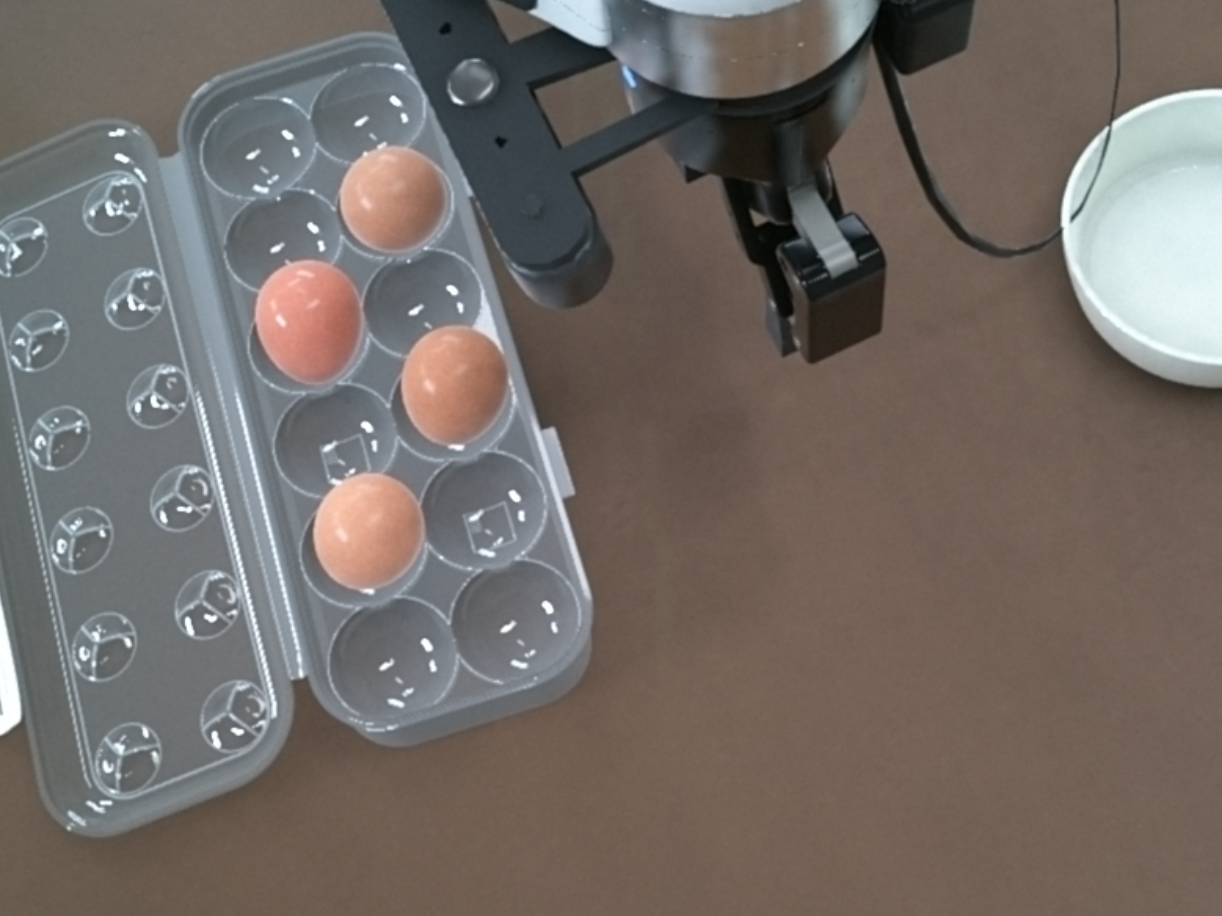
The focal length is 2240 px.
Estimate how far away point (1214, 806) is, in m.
0.793
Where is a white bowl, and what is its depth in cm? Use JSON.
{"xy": [1189, 265], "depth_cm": 87.8}
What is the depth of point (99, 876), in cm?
83.1
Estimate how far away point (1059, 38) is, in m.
0.932
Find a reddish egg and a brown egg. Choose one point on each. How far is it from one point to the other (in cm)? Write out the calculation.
Reddish egg: pixel (328, 325), depth ≈ 86.1 cm
Brown egg: pixel (472, 388), depth ≈ 84.0 cm
Offset in the image plane ≈ 6.2 cm
Depth offset = 86.1 − 84.0 = 2.1 cm
Straight-line distance = √(offset in the image plane² + depth offset²) = √(6.2² + 2.1²) = 6.5 cm
